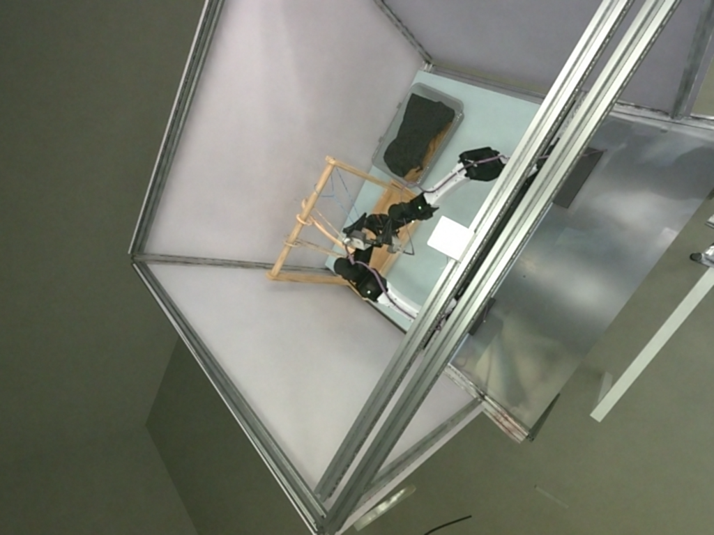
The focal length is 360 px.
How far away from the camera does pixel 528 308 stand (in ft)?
4.632

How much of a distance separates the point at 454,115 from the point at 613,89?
125.3 cm

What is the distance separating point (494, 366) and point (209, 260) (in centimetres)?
123.3

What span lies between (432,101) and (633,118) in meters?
0.762

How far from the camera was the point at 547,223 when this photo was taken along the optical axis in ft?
4.554

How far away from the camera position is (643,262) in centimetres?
121.2

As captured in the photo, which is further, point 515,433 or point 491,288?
point 515,433

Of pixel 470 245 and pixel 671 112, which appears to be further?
pixel 671 112

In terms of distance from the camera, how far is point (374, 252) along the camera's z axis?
6.082 ft

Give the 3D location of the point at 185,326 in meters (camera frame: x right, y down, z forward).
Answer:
(-0.492, 0.169, 1.033)

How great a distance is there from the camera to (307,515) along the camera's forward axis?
0.719m

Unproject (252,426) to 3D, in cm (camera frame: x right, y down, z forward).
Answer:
(-23.8, 36.4, 82.4)

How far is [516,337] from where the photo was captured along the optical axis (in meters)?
1.434

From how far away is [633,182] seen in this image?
1239 mm

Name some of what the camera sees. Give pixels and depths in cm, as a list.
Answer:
- dark dotted garment (424, 113): 164.6 cm

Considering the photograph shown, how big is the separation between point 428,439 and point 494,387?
1.639 ft

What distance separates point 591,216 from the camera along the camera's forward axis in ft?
4.282

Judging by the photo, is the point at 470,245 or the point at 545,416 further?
the point at 545,416
